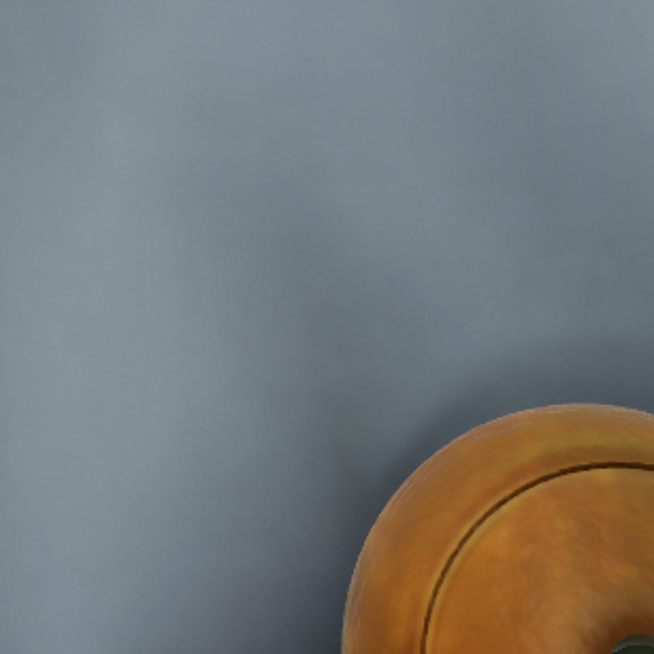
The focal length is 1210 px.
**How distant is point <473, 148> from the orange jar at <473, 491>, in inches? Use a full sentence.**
Taking depth into account, the orange jar at <473, 491> and point <473, 148> are 4.0 inches apart.

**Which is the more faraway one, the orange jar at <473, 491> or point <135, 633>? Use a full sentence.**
Depth comparison of the orange jar at <473, 491> and point <135, 633>: the farther is point <135, 633>.

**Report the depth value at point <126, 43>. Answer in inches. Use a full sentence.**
Along the camera's viewing axis, point <126, 43> is 11.9 inches out.

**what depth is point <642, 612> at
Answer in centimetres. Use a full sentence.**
The camera is separated from point <642, 612> by 20.9 centimetres.

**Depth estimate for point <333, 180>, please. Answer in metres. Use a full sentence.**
Point <333, 180> is at a depth of 0.297 metres.

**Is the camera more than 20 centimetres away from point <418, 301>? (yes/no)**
yes

